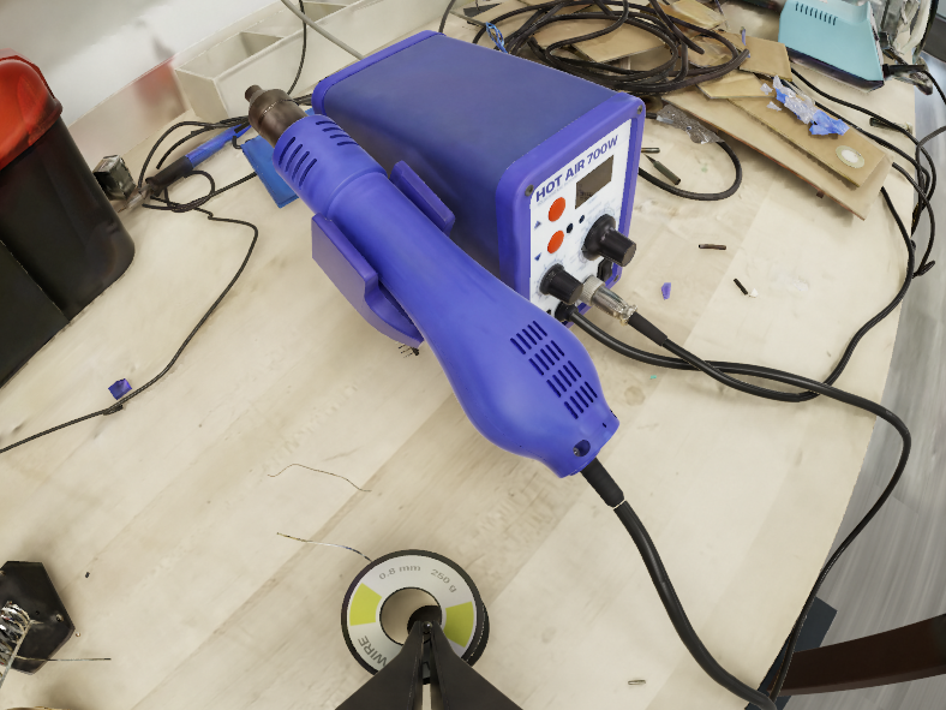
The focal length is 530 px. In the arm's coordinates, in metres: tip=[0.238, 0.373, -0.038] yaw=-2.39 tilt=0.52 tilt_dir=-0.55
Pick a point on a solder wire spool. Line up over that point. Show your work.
Solder wire spool: pixel (379, 601)
Spot straight below the gripper: (445, 642)
Error right in the image ≈ -0.019 m
Error up in the image ≈ 0.014 m
Image right, in the arm's axes = (cos(yaw), sin(yaw)) = (cos(-2.39), sin(-2.39)) = (-0.731, -0.683)
Image up, in the arm's axes = (-sin(yaw), cos(yaw)) = (0.683, -0.731)
Move = error right × image right + error up × image up = -0.019 × (-0.731, -0.683) + 0.014 × (0.683, -0.731) = (0.023, 0.003) m
New position = tip + move = (0.238, 0.373) + (0.023, 0.003) = (0.261, 0.376) m
Length of the move = √(0.023² + 0.003²) = 0.023 m
Lined up before the move (within 0.02 m)? 0.023 ≥ 0.02, so no
